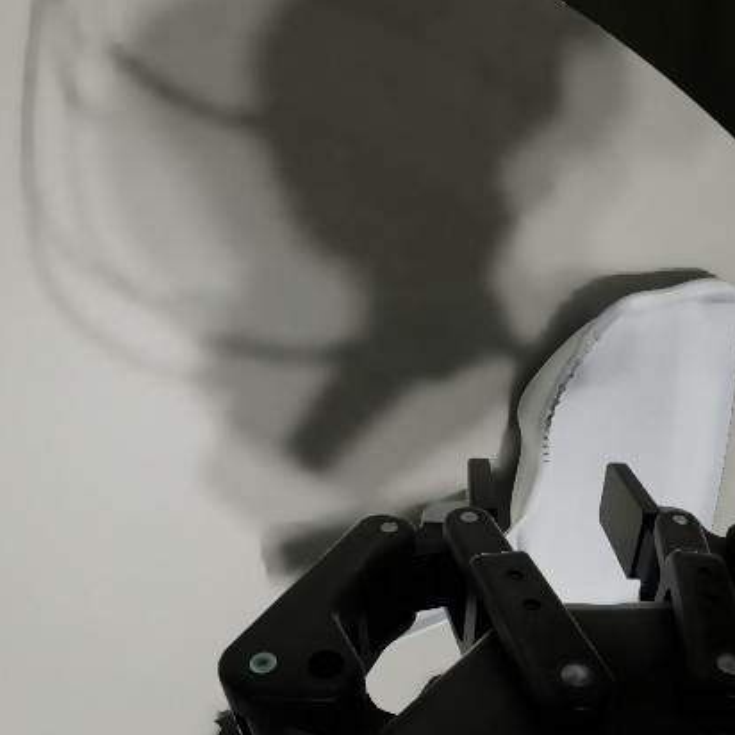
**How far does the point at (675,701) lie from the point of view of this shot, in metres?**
~0.056 m

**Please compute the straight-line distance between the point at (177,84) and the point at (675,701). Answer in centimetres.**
~26.0 cm

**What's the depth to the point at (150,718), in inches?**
~9.9 in

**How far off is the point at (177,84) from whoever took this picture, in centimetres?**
~19.8 cm

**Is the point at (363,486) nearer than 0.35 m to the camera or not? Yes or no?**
yes

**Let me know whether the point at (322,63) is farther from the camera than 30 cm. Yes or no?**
no

